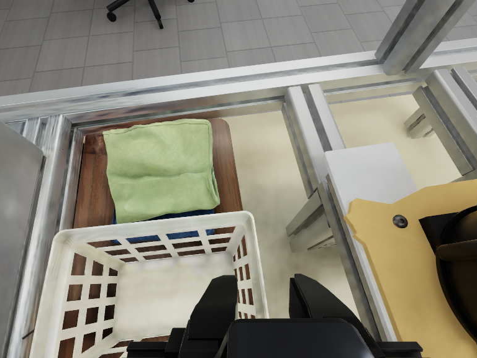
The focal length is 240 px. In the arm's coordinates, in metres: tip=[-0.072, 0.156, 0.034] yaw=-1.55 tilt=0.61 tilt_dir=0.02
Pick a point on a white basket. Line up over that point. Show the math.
White basket: at (176, 284)
Where the gripper would land: (256, 287)
Offset right in the image ≈ -0.068 m
Offset up in the image ≈ 0.001 m
Image right, in the arm's axes = (cos(yaw), sin(yaw)) = (cos(-1.55), sin(-1.55)) = (0.021, -1.000)
Image up, in the arm's axes = (-sin(yaw), cos(yaw)) = (1.000, 0.021)
Move = offset right * image right + offset up * image up = -0.068 * (0.021, -1.000) + 0.001 * (1.000, 0.021) = (0.000, 0.068) m
New position = tip + move = (-0.072, 0.156) + (0.000, 0.068) = (-0.072, 0.224) m
Distance to move = sqrt(0.000^2 + 0.068^2) = 0.068 m
Lined up before the move (within 0.02 m)? 0.068 >= 0.02, so no
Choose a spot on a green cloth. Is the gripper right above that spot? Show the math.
Green cloth: at (140, 165)
Where the gripper would land: (256, 287)
Offset right in the image ≈ -0.111 m
Offset up in the image ≈ 0.110 m
Image right, in the arm's axes = (cos(yaw), sin(yaw)) = (cos(-1.55), sin(-1.55)) = (0.021, -1.000)
Image up, in the arm's axes = (-sin(yaw), cos(yaw)) = (1.000, 0.021)
Move = offset right * image right + offset up * image up = -0.111 * (0.021, -1.000) + 0.110 * (1.000, 0.021) = (0.108, 0.113) m
New position = tip + move = (-0.072, 0.156) + (0.108, 0.113) = (0.036, 0.269) m
Distance to move = sqrt(0.108^2 + 0.113^2) = 0.156 m
Lined up (within 0.02 m)? 0.156 >= 0.02, so no
